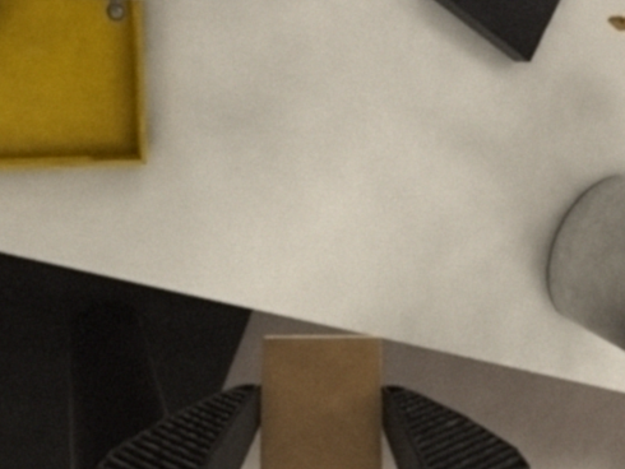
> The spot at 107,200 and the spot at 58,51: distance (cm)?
I'd say 8.8cm.
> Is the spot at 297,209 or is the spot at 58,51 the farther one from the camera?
The spot at 297,209 is further away.
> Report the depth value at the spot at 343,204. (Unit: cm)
It's 39.5cm away.
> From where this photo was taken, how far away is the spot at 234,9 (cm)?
Roughly 32.0cm from the viewpoint.
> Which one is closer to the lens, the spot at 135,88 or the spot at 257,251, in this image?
Pretty sure it's the spot at 135,88.
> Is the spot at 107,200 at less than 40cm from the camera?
yes
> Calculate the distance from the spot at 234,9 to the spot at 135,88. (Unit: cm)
Around 7.6cm.
